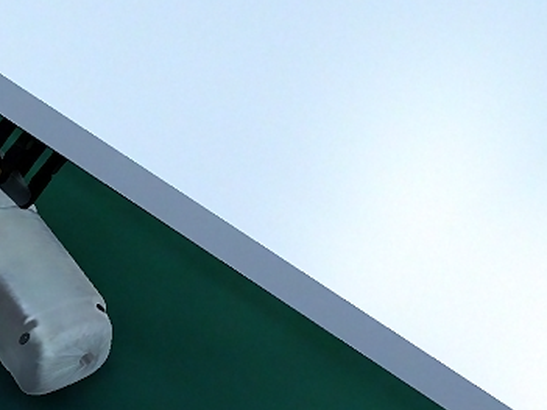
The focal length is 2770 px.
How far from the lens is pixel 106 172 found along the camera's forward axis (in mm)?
1110

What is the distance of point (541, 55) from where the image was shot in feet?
3.907

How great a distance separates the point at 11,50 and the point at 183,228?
4.26 inches

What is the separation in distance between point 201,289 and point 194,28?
0.575m

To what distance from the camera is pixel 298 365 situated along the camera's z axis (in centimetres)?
169.0

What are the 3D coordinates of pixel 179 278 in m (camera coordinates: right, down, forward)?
(-0.058, 0.046, 1.729)

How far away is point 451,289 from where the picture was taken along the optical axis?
3.518 ft

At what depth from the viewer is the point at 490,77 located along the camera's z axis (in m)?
1.174

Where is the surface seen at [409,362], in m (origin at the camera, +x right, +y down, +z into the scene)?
(0.051, 0.060, 1.053)

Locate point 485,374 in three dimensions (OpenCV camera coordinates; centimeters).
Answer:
(7.9, 6.4, 104.1)

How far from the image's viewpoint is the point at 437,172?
112.2 centimetres

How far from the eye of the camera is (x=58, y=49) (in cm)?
114.0

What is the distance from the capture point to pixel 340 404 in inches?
65.81

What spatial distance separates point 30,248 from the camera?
5.413 ft
